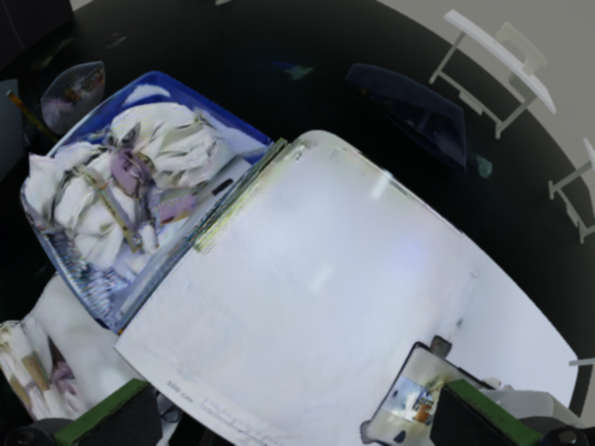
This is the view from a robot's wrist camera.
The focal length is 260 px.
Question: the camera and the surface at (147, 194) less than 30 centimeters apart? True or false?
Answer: false

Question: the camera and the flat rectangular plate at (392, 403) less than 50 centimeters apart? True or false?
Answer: true

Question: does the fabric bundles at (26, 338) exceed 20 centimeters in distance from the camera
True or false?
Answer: true

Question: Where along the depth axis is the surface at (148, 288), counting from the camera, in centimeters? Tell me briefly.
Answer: 34.6 centimeters, roughly.

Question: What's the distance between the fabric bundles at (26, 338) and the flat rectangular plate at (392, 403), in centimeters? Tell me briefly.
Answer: Approximately 85.0 centimeters.

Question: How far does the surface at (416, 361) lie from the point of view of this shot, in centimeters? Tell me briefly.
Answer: 36.8 centimeters, roughly.

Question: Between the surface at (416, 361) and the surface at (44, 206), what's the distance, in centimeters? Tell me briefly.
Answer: Looks like 76.3 centimeters.

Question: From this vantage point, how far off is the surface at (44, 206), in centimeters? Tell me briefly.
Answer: That's 34.6 centimeters.

